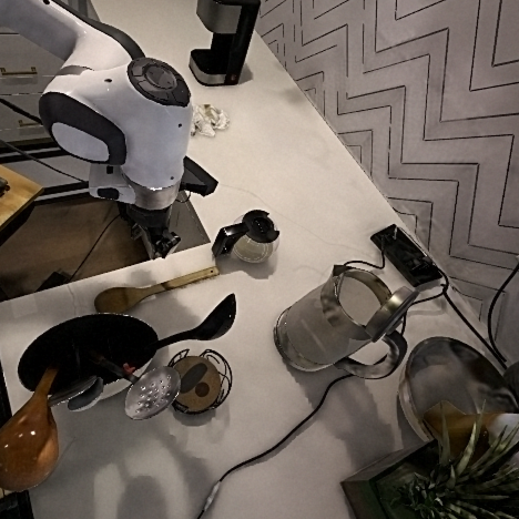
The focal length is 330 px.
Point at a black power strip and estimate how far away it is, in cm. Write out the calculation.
Pixel: (402, 253)
Endpoints: (383, 229), (431, 282)
Apparent size = √((431 - 383)² + (282 - 229)²) = 72 px
Physical size ≈ 19.7 cm
Distance = focal length · physical size / apparent size = 330 · 19.7 / 72 = 90.3 cm
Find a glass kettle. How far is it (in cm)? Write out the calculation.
Pixel: (331, 325)
Endpoints: (288, 308), (401, 333)
Apparent size = √((401 - 288)² + (333 - 308)²) = 116 px
Physical size ≈ 22.0 cm
Distance = focal length · physical size / apparent size = 330 · 22.0 / 116 = 62.6 cm
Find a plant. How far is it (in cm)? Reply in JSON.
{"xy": [409, 492], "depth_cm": 50.4}
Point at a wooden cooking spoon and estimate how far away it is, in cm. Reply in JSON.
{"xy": [122, 298], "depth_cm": 72.2}
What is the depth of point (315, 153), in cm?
111.8
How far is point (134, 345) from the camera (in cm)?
66.3
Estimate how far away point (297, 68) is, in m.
1.268
